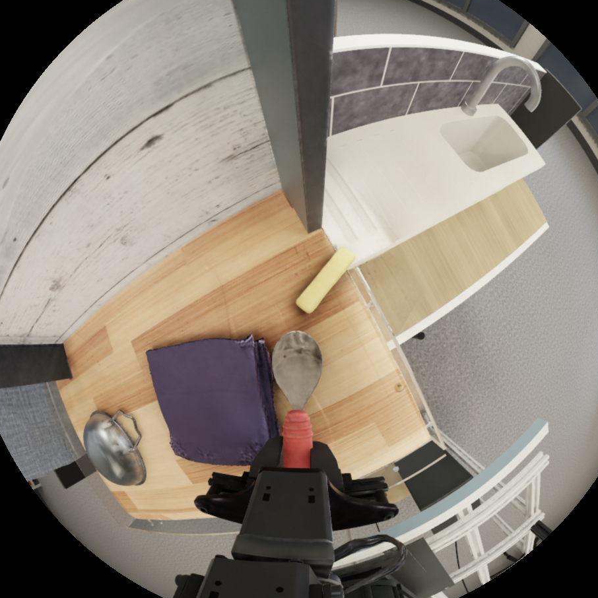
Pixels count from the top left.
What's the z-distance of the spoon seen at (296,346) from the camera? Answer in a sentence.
The camera is 14.5 cm from the spoon seen at (296,346).
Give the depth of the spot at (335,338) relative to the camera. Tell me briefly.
Looks like 17.1 cm.
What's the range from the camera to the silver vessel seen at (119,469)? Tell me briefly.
Somewhere near 14.8 cm.
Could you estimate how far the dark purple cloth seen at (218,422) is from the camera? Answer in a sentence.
I'd say 16.6 cm.
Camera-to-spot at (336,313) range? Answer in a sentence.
Its depth is about 17.3 cm.
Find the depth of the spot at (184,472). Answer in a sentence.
That's 17.0 cm.
